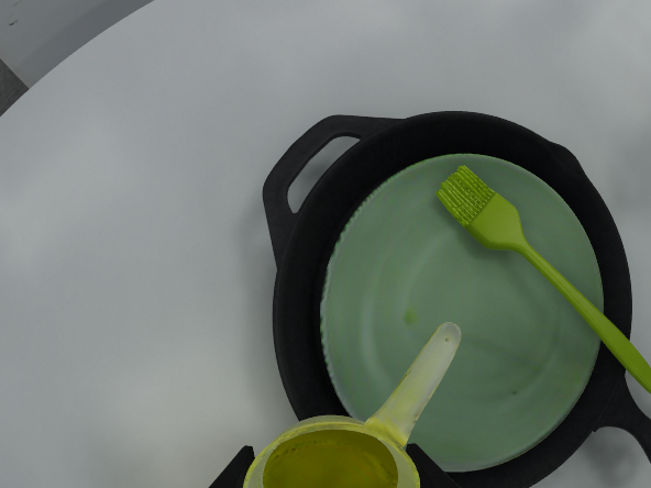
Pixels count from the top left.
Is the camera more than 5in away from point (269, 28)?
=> yes
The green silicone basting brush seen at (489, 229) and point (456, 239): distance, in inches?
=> 0.8in
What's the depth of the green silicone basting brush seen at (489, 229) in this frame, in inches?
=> 6.8in
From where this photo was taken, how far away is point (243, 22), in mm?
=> 227mm
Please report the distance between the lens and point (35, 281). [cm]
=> 17.7cm
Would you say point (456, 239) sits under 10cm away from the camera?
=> no
